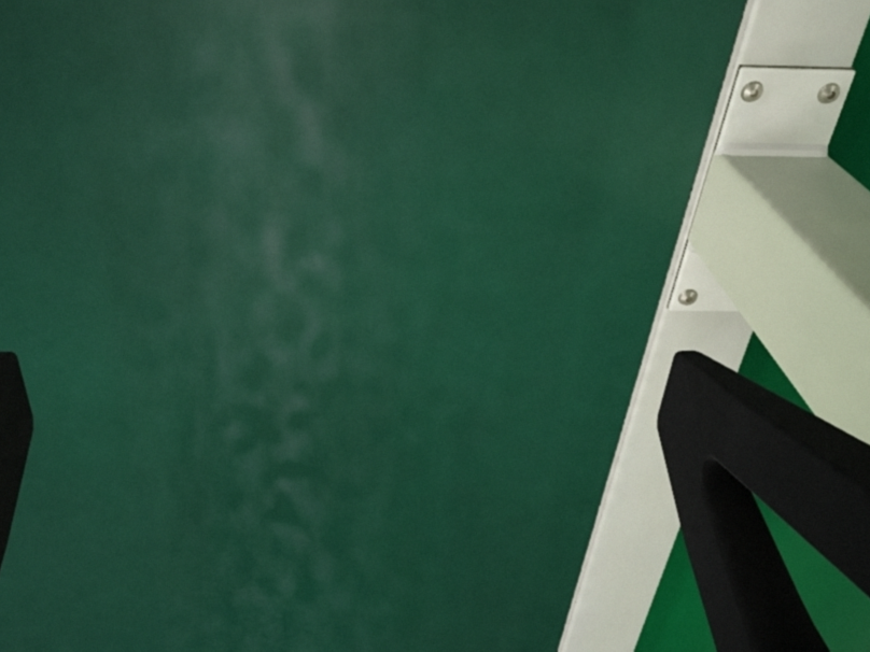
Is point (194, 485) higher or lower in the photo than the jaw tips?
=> lower
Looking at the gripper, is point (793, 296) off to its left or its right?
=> right
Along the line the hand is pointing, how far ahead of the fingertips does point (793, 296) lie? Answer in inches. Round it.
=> 4
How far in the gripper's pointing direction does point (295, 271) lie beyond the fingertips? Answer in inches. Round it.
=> 7
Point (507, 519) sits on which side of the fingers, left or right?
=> right
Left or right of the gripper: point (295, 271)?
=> left
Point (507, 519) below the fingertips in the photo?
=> yes
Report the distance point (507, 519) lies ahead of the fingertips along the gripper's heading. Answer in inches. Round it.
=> 7
